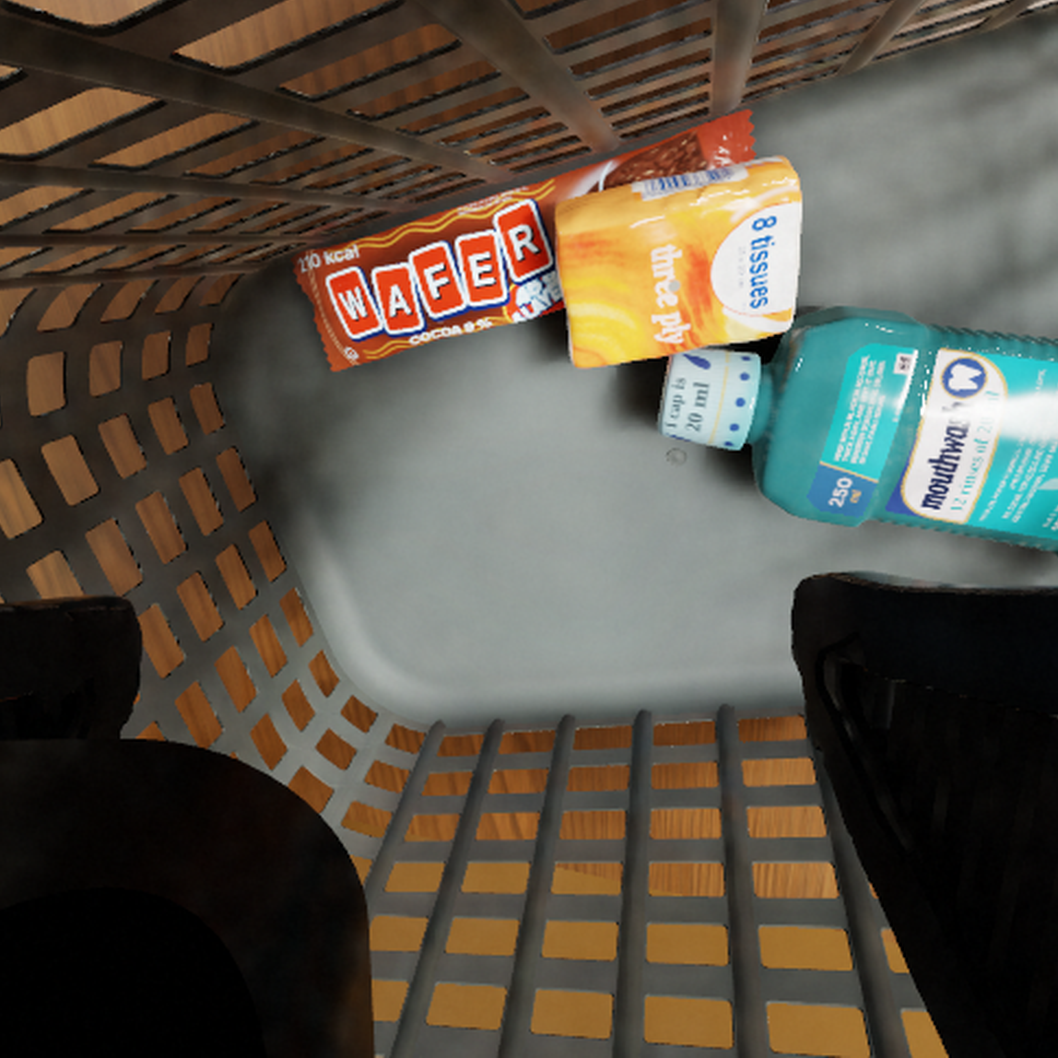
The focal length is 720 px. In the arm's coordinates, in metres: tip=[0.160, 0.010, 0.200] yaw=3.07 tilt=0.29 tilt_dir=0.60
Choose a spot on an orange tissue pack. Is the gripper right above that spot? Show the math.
Orange tissue pack: at (739, 234)
Where the gripper would land: (594, 354)
Gap right in the picture: about 0.042 m
Gap up in the picture: about 0.039 m
Picture right, in the arm's axes = (cos(yaw), sin(yaw)) = (cos(3.07), sin(3.07)) = (-0.997, 0.072)
Picture up, in the arm's axes = (-sin(yaw), cos(yaw)) = (-0.072, -0.997)
Move = gap right * picture right + gap up * picture up = 0.042 * (-0.997, 0.072) + 0.039 * (-0.072, -0.997) = (-0.045, -0.036) m
Target = tip + move = (0.160, 0.010) + (-0.045, -0.036) = (0.115, -0.026) m
Length of the move = sqrt((-0.045)^2 + (-0.036)^2) = 0.058 m
Lined up (within 0.02 m)? 0.058 >= 0.02, so no
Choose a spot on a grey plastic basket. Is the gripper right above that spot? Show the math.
Grey plastic basket: at (534, 569)
Where the gripper would land: (594, 354)
Gap right in the picture: about -0.025 m
Gap up in the picture: about -0.109 m
Picture right, in the arm's axes = (cos(yaw), sin(yaw)) = (cos(3.07), sin(3.07)) = (-0.997, 0.072)
Picture up, in the arm's axes = (-sin(yaw), cos(yaw)) = (-0.072, -0.997)
Move = gap right * picture right + gap up * picture up = -0.025 * (-0.997, 0.072) + (-0.109) * (-0.072, -0.997) = (0.033, 0.107) m
Target = tip + move = (0.160, 0.010) + (0.033, 0.107) = (0.193, 0.117) m
Length of the move = sqrt(0.033^2 + 0.107^2) = 0.112 m
Lined up (within 0.02 m)? 0.112 >= 0.02, so no
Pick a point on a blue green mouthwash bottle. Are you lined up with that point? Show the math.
Blue green mouthwash bottle: at (927, 407)
Where the gripper would land: (594, 354)
Gap right in the picture: about 0.105 m
Gap up in the picture: about -0.011 m
Picture right, in the arm's axes = (cos(yaw), sin(yaw)) = (cos(3.07), sin(3.07)) = (-0.997, 0.072)
Picture up, in the arm's axes = (-sin(yaw), cos(yaw)) = (-0.072, -0.997)
Move = gap right * picture right + gap up * picture up = 0.105 * (-0.997, 0.072) + (-0.011) * (-0.072, -0.997) = (-0.104, 0.019) m
Target = tip + move = (0.160, 0.010) + (-0.104, 0.019) = (0.056, 0.029) m
Length of the move = sqrt((-0.104)^2 + 0.019^2) = 0.106 m
Lined up (within 0.02 m)? 0.106 >= 0.02, so no
